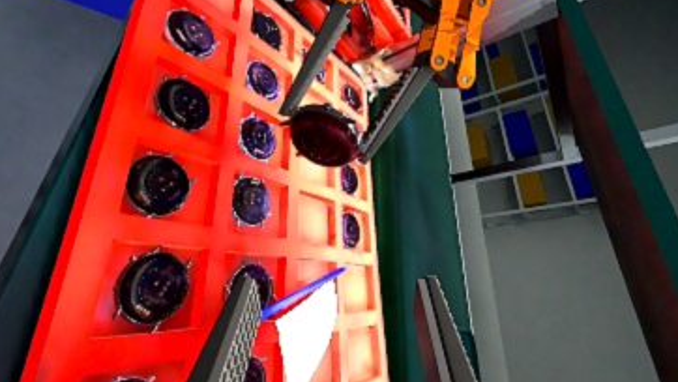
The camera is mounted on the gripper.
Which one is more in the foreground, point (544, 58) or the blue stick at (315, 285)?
The blue stick at (315, 285).
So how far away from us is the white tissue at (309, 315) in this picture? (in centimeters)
30.8 cm.
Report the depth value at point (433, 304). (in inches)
4.7 in.
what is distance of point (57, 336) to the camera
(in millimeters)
176 mm.
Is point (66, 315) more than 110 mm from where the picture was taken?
Yes.
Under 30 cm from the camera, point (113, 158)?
Yes.
